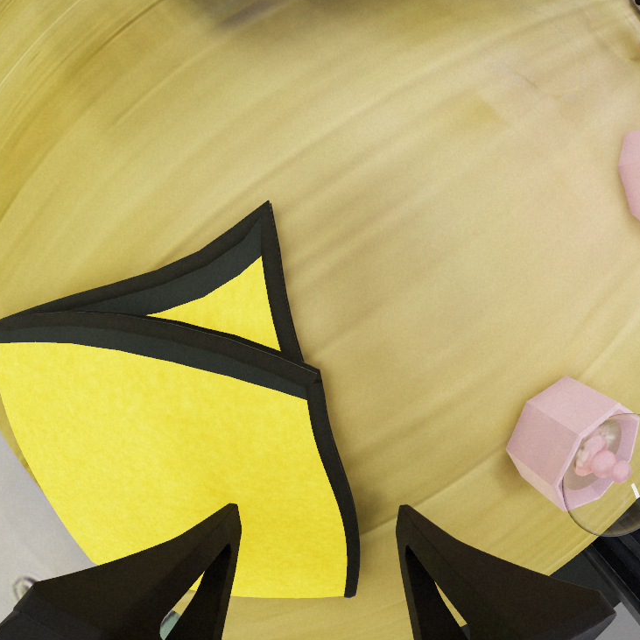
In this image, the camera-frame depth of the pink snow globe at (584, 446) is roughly 3 in.
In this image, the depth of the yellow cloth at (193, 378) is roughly 4 in.
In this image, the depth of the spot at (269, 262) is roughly 4 in.
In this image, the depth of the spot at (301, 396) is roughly 4 in.
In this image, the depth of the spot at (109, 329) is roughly 4 in.
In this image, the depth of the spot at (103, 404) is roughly 4 in.
